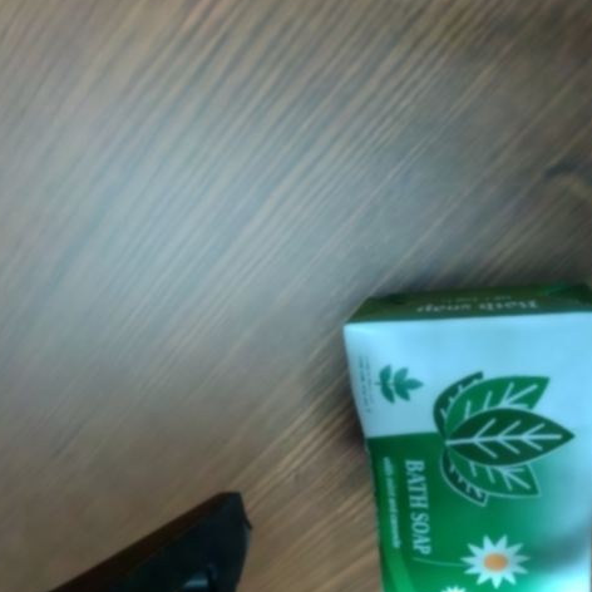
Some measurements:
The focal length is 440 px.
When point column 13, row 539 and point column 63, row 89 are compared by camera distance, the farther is point column 13, row 539.
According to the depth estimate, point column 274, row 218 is 11 centimeters from the camera.
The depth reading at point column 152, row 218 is 12 centimeters.
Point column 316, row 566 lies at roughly 15 centimeters from the camera.
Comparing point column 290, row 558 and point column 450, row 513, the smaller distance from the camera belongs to point column 450, row 513.
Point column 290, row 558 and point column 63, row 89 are 14 centimeters apart.
